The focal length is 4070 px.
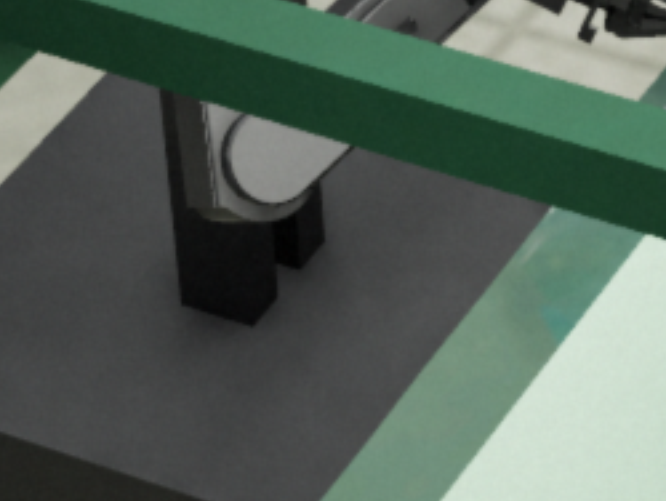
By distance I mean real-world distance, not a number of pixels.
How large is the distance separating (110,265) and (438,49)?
83.99 inches

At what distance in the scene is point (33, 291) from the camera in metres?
3.965

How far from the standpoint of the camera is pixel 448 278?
3946mm

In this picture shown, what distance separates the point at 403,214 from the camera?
4027 millimetres

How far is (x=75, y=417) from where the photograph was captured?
150.34 inches

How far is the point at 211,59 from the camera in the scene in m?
1.903

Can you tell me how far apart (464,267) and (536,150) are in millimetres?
2128

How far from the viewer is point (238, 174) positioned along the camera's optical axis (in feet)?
10.681

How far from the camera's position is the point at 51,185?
13.433 ft

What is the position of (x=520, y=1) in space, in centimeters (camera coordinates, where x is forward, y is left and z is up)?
(472.1, -21.8, 28.9)

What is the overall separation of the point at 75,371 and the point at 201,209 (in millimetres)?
576

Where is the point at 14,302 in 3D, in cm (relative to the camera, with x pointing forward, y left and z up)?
(395.4, 30.9, -5.0)

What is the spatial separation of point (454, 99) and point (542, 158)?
50 millimetres

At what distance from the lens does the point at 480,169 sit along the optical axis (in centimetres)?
185.6

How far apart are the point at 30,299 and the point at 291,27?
2.084m

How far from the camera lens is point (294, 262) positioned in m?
3.965

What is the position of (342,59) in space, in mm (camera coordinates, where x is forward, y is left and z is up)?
(1874, -4, 88)
